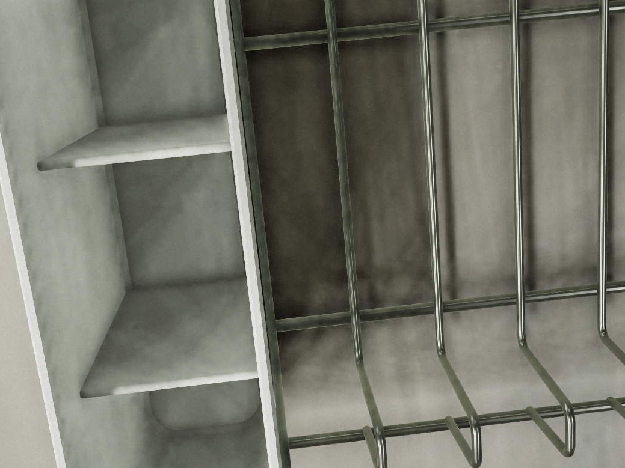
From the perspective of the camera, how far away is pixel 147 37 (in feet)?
0.691

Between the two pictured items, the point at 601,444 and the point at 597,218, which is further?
the point at 601,444

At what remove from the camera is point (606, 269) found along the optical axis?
0.789ft

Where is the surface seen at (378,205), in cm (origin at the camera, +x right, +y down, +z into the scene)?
(2.1, -0.9, 24.6)

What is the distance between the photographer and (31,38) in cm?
16.0

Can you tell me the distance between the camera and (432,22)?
219mm

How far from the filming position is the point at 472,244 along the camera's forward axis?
0.826 feet

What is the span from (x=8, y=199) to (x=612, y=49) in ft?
0.600

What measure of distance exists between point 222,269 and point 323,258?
1.41 inches

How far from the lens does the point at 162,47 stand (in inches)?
8.33

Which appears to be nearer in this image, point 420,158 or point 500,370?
point 420,158

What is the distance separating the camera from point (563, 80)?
24.0 cm

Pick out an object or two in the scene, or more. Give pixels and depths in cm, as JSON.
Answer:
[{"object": "wire dish rack", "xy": [607, 9], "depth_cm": 22.0}]

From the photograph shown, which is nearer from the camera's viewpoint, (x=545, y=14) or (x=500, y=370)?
(x=545, y=14)

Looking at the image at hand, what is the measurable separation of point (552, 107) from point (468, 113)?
0.026m

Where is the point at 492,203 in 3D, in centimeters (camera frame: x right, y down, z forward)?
(5.7, -1.0, 24.9)

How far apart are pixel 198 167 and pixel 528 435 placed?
14.8 cm

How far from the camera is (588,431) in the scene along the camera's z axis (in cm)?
27.3
